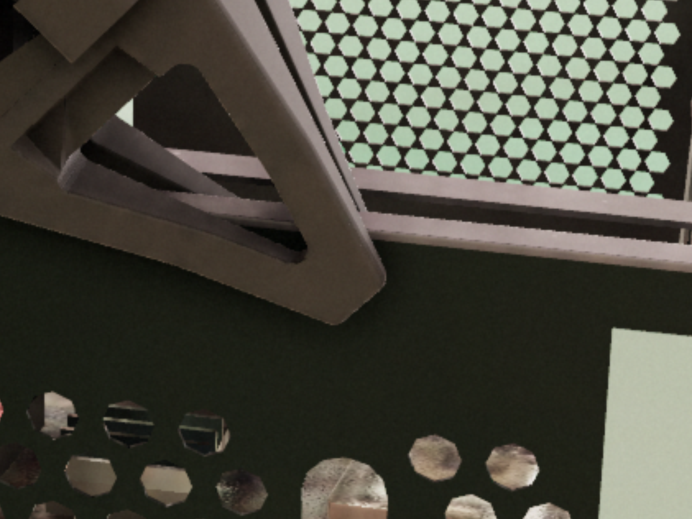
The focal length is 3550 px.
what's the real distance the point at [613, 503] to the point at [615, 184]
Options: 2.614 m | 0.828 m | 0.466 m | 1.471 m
0.466 m

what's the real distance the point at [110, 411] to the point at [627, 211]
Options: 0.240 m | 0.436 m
0.240 m

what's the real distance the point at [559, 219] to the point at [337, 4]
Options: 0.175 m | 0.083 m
0.083 m

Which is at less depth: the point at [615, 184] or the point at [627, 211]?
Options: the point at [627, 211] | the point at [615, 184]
the point at [627, 211]

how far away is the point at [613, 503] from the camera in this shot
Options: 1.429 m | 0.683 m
0.683 m

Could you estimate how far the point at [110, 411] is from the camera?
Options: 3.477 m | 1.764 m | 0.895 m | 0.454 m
0.895 m

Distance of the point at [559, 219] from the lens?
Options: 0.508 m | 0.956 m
0.956 m

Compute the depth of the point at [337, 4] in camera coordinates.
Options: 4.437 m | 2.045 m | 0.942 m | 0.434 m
0.942 m

